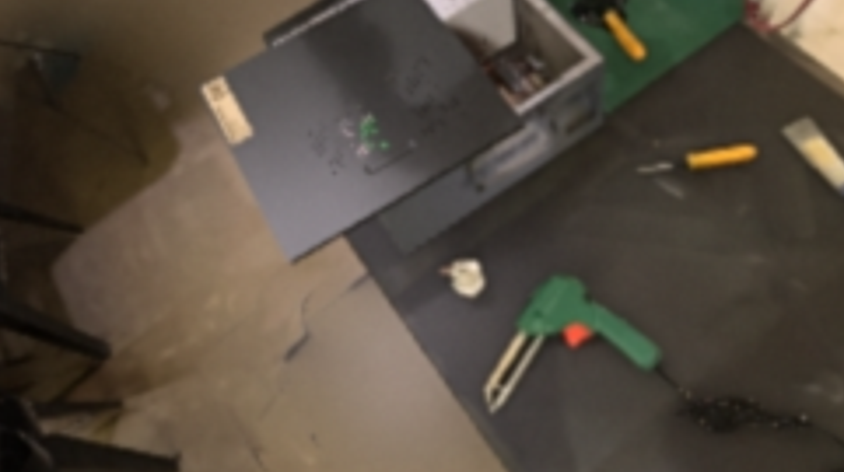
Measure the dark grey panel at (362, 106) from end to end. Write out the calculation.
Real size ≈ 36.4 cm
Opposite edges: (242, 177), (465, 47)
Size in the image = √((465 − 242)² + (177 − 47)²) = 258 px
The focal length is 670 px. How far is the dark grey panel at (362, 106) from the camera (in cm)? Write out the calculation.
Depth = focal length × real size ÷ size in the image = 670 × 36.4 ÷ 258 = 94.5 cm
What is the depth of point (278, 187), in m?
0.906
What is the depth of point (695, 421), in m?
0.852
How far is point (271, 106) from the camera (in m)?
0.965
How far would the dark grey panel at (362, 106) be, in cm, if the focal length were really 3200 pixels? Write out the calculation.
Depth = focal length × real size ÷ size in the image = 3200 × 36.4 ÷ 258 = 451.5 cm
